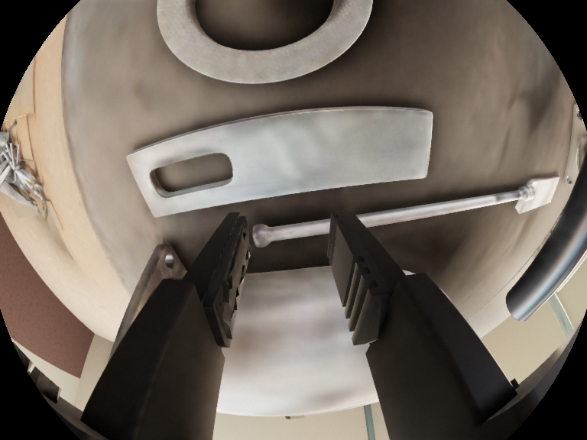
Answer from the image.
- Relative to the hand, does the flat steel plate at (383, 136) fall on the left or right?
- In this image, the flat steel plate at (383, 136) sits on the gripper's right.
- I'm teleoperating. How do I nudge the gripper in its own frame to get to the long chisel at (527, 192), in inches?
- Using the gripper's own axes, the move from the fingertips to the long chisel at (527, 192) is 8.2 in to the right, 0.5 in up and 1.3 in forward.
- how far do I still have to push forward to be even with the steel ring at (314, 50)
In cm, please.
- Along where the gripper points, the separation between its tips and the steel ring at (314, 50) is 2.3 cm.
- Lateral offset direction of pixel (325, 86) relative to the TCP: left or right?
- Horizontally, pixel (325, 86) is offset from the gripper to the right.
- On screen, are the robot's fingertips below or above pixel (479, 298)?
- The robot's fingertips appear above pixel (479, 298) in the 2D image.
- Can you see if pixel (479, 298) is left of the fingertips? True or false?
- false
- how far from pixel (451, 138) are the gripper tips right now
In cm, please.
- The straight-line distance between the gripper tips and pixel (451, 138) is 10.9 cm.
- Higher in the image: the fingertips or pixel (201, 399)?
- In the image, the fingertips appear higher than pixel (201, 399).
